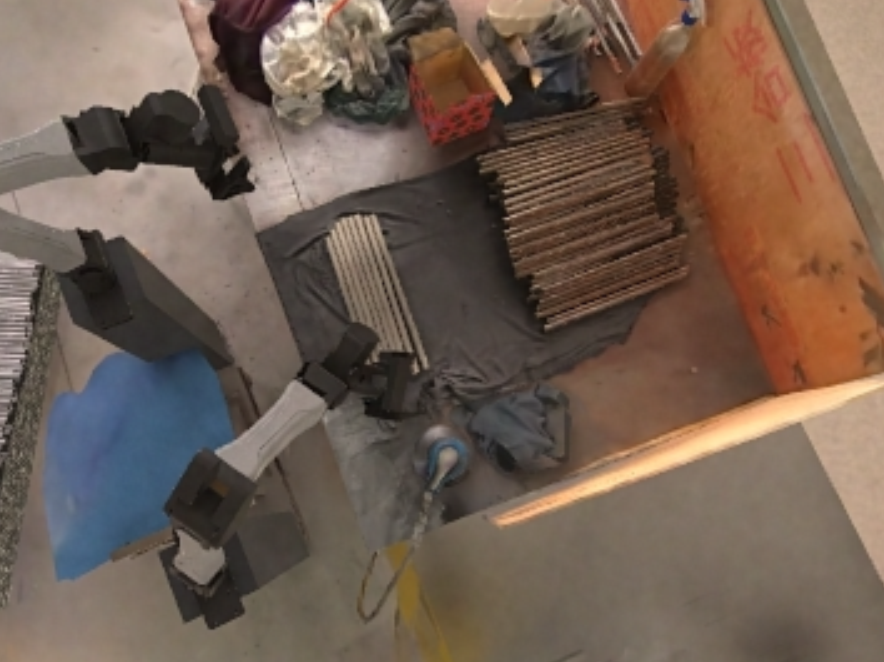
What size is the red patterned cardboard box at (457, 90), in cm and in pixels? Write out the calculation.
True size ≈ 21.1 cm
Endpoints: (432, 32), (475, 129)
Size in pixels = √((475 - 432)² + (129 - 32)²) = 106 px
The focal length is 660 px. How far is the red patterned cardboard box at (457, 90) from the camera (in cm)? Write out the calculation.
Distance = focal length × true size / size in pixels = 660 × 21.1 / 106 = 131.4 cm
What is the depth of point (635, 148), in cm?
145.8
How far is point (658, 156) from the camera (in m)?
1.44
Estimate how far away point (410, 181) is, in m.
1.43
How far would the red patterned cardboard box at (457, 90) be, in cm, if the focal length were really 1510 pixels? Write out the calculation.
Distance = focal length × true size / size in pixels = 1510 × 21.1 / 106 = 300.6 cm
